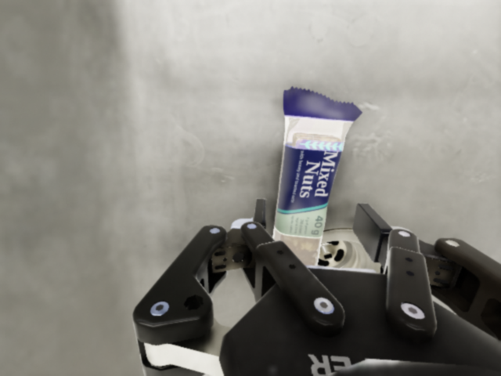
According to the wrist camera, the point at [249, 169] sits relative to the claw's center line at twenty-seven millimetres up.
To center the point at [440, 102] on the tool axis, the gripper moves seventy-four millimetres right and seventy-three millimetres up.
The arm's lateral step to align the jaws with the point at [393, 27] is thirty-eight millimetres right.
